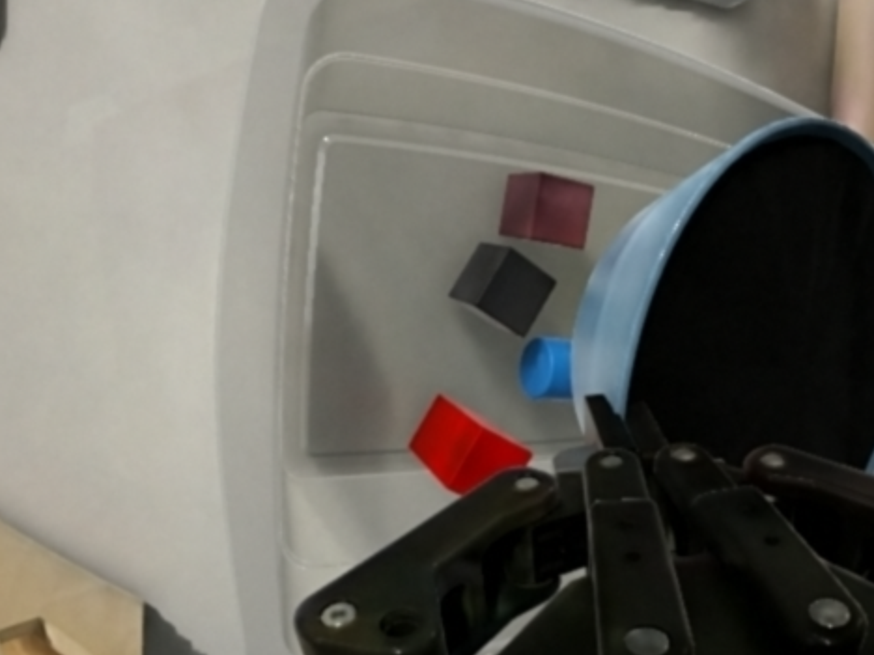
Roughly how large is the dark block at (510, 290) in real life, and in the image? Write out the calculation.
Real size ≈ 3.8 cm
Edge pixels: (467, 265), (541, 309)
Size in the image = sqrt((541 - 467)^2 + (309 - 265)^2) = 86 px
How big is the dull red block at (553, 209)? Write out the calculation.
Real size ≈ 3.8 cm
Edge pixels: (504, 201), (589, 215)
Size in the image = sqrt((589 - 504)^2 + (215 - 201)^2) = 86 px
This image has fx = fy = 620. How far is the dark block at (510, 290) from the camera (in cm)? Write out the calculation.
Depth = focal length * real size / size in the image = 620 * 3.8 / 86 = 27.4 cm
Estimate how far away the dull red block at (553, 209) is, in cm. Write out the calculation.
Depth = focal length * real size / size in the image = 620 * 3.8 / 86 = 27.4 cm
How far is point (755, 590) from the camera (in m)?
0.081
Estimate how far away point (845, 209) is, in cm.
19.1
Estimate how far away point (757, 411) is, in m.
0.189
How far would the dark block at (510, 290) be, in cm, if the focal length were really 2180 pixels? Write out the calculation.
Depth = focal length * real size / size in the image = 2180 * 3.8 / 86 = 96.3 cm
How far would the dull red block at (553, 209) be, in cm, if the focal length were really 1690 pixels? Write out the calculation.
Depth = focal length * real size / size in the image = 1690 * 3.8 / 86 = 74.7 cm
